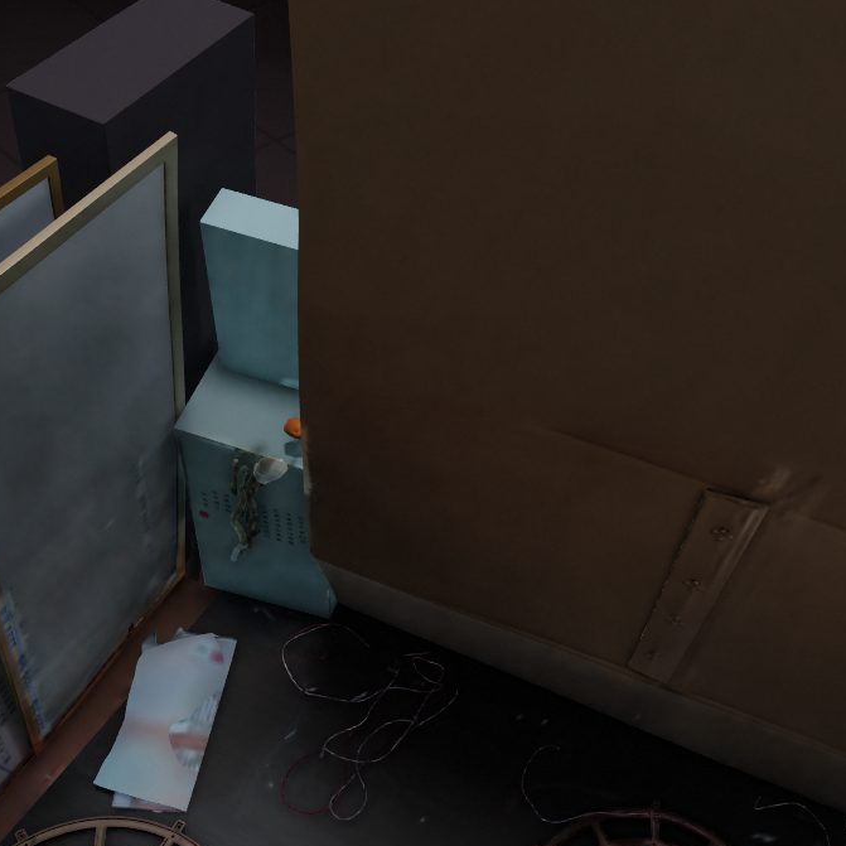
Looking at the paper sheet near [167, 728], how wide is it?
Answer:
About 8.5 centimeters.
How far from the camera would you say the paper sheet is?
Answer:
About 105.7 centimeters from the camera.
length the paper sheet please
Answer:
About 18.5 centimeters.
